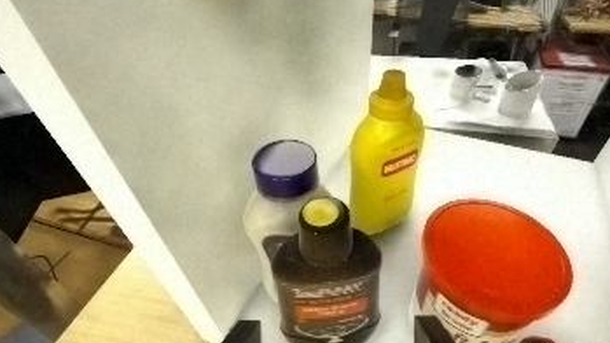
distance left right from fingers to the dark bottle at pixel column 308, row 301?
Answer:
Left: 2.1 cm
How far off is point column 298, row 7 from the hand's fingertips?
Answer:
Roughly 24.3 cm
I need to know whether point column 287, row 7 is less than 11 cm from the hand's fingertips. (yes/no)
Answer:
No
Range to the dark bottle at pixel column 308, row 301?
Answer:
Roughly 20.8 cm
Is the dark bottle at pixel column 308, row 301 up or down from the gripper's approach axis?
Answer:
Down
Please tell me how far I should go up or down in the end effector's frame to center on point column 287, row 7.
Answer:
Up: 19.6 cm
